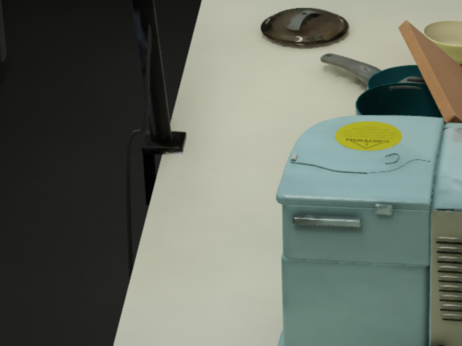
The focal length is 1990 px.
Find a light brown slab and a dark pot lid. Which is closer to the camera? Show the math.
Light brown slab: pixel (448, 96), depth ≈ 211.5 cm
Dark pot lid: pixel (294, 33), depth ≈ 254.7 cm
Compare the depths: 211.5 < 254.7
Closer: light brown slab
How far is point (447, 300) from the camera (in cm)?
176.9
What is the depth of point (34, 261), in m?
3.590
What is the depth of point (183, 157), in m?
2.276
